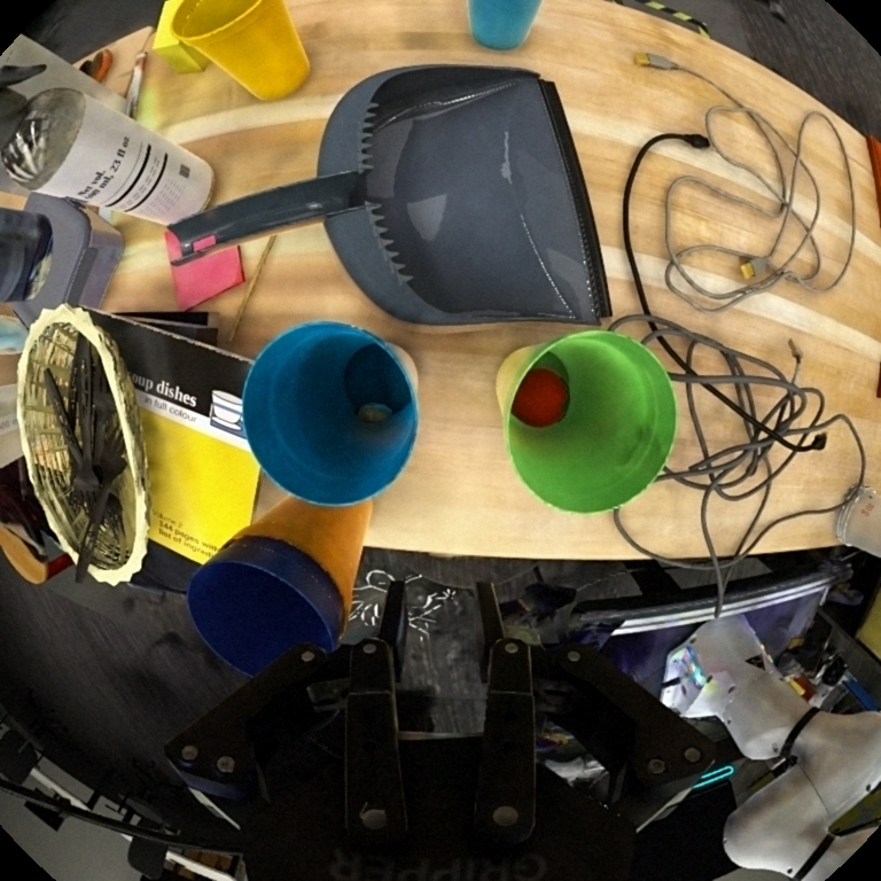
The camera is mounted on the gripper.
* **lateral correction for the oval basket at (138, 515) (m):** 0.220 to the left
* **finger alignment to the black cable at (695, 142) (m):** 0.232 to the right; 0.305 up
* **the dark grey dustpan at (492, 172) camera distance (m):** 0.265
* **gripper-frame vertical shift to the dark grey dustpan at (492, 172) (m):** 0.240 up
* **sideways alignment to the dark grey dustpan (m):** 0.041 to the right
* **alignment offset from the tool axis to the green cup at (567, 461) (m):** 0.079 to the right; 0.029 up
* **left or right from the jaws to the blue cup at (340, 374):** left
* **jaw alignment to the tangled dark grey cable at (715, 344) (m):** 0.231 to the right; 0.112 up
